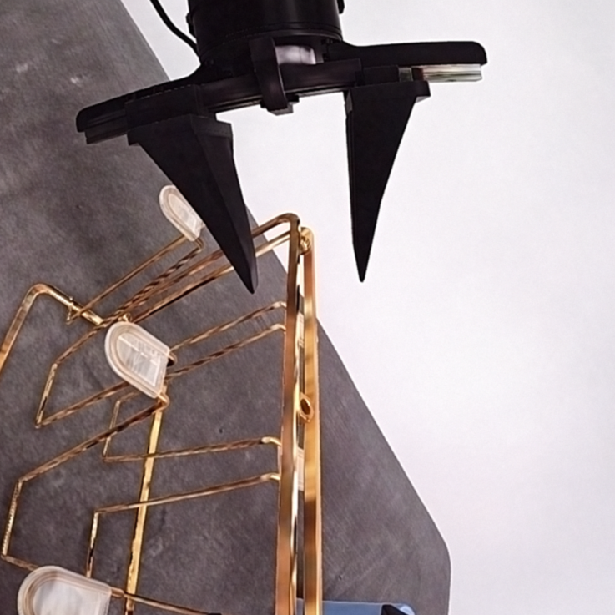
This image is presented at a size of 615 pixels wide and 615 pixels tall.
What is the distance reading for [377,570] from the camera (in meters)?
0.476

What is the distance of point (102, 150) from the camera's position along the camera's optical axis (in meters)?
0.357

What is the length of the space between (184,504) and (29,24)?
481 millimetres

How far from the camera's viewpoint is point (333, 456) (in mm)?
502

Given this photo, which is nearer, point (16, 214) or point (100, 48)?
point (16, 214)

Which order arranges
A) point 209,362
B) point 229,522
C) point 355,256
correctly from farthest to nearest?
point 209,362 > point 229,522 > point 355,256

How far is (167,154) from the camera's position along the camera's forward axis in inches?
5.64

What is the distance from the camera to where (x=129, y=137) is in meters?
0.141

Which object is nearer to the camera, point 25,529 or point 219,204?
point 219,204

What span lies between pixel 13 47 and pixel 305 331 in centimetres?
38.9

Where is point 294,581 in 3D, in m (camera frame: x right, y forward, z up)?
(-0.003, 0.101, -0.075)

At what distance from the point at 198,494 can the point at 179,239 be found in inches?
4.90

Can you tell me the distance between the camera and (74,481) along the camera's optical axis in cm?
22.0

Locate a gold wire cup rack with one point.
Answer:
(67, 608)

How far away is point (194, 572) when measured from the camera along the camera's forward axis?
0.856 feet

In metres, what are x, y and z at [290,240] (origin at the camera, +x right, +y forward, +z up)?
(-0.008, 0.206, 0.032)

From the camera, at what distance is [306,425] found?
148 mm

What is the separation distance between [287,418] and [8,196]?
0.862 ft
